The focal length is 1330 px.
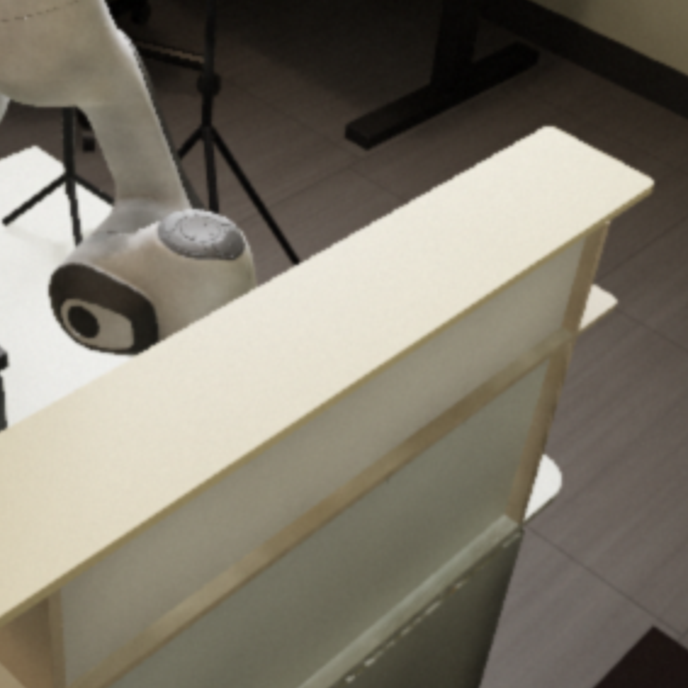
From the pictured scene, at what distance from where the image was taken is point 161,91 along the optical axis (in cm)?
307.3

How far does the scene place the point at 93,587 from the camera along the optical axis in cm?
85.3

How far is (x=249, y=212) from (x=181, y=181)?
1564 millimetres

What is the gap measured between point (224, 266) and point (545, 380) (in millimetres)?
376

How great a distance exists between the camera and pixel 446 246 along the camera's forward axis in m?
1.086

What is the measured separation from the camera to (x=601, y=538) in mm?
2154

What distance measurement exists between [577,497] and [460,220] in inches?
47.08

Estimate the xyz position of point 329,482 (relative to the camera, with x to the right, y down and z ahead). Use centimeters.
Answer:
(-1.1, 10.8, 103.7)

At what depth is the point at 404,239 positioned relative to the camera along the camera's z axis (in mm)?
1088

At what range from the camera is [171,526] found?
2.914ft

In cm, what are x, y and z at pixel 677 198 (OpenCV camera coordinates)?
(74.0, -32.4, 295.7)

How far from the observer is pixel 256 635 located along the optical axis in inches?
43.02

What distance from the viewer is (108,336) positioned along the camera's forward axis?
3.637ft

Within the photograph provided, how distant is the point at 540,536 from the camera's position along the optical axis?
84.43 inches

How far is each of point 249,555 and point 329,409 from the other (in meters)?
0.127

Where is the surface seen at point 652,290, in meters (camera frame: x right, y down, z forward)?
(0.623, -0.108, 2.684)

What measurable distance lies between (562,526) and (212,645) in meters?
1.216
